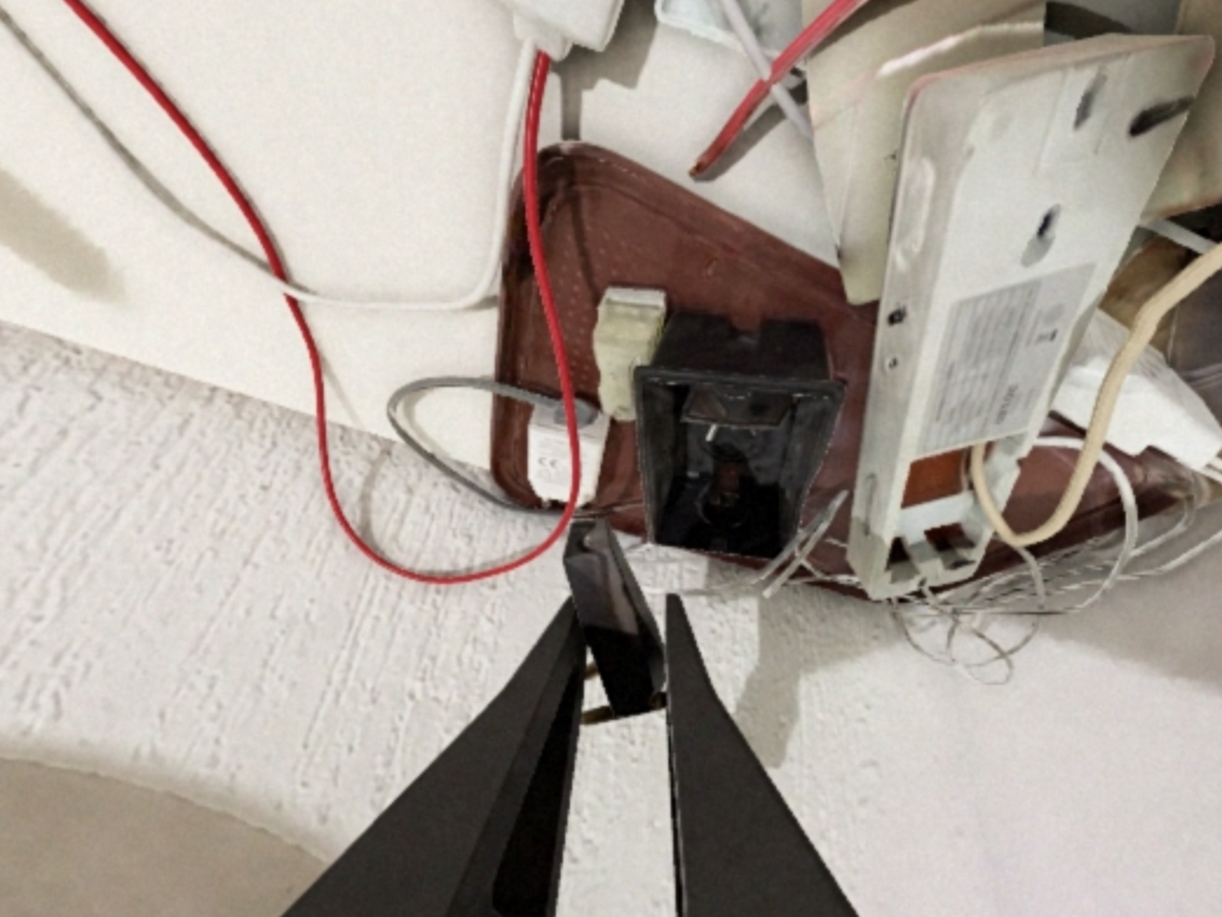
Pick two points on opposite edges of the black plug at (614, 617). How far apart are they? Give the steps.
Physical size ≈ 4.8 cm
Edge pixels: (601, 516), (627, 717)
Apparent size = √((627 - 601)² + (717 - 516)²) = 203 px
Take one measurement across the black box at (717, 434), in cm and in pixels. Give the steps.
Physical size ≈ 6.6 cm
Edge pixels: (635, 427), (829, 444)
Apparent size = √((829 - 635)² + (444 - 427)²) = 195 px
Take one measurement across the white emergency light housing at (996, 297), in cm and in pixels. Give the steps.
Physical size ≈ 5.7 cm
Edge pixels: (886, 246), (1083, 337)
Apparent size = √((1083 - 886)² + (337 - 246)²) = 217 px
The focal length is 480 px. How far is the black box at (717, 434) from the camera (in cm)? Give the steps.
Depth = focal length · physical size / apparent size = 480 · 6.6 / 195 = 16.2 cm
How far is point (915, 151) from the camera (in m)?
0.103
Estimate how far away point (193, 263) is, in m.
0.182
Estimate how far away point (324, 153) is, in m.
0.147
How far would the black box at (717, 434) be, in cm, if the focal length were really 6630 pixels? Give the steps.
Depth = focal length · physical size / apparent size = 6630 · 6.6 / 195 = 224.4 cm
